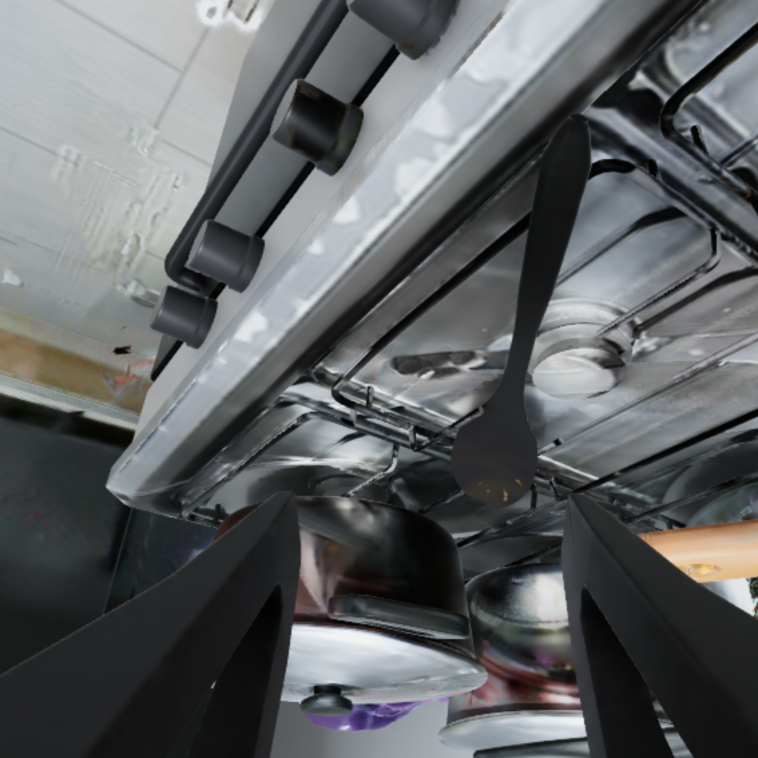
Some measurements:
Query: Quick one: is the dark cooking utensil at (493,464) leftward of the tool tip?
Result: no
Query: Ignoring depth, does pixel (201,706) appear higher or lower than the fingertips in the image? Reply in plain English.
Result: In the image, pixel (201,706) appears lower than the fingertips.
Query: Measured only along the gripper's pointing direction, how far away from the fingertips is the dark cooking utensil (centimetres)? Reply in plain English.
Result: Approx. 27.5cm.
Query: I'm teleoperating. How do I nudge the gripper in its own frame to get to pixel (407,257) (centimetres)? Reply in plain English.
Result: Go 1.2cm to the left, 3.4cm down and 22.5cm forward.
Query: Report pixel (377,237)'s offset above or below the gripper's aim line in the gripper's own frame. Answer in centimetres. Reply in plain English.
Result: The up/down offset of pixel (377,237) from the tool axis, in the gripper's frame, is 2.3cm down.
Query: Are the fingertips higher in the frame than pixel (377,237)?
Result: No.
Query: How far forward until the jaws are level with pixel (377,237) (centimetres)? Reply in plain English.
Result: 22.1cm.
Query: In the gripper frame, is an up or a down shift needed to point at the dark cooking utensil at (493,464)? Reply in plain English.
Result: Move down.
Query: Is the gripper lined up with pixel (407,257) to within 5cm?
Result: yes
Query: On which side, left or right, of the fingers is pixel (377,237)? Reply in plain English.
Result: Left, judging by the image.
